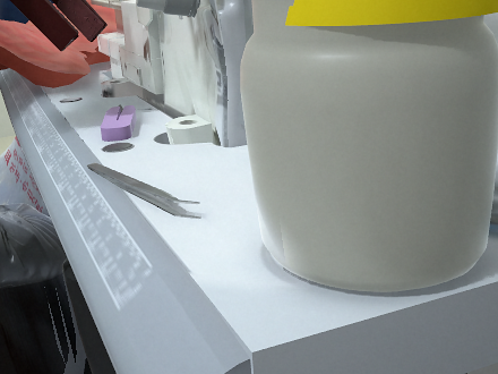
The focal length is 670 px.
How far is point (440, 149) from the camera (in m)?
0.254
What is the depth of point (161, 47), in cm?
64.2
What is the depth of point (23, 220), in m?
1.317
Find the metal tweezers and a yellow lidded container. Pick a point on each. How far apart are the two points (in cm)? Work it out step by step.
Metal tweezers: at (139, 192), depth ≈ 42.6 cm
Yellow lidded container: at (381, 155), depth ≈ 25.3 cm
Difference in the image plane ≈ 11.5 cm
Depth difference = 42.6 − 25.3 = 17.3 cm
Distance = √(difference in the image plane² + depth difference²) = √(11.5² + 17.3²) = 20.8 cm
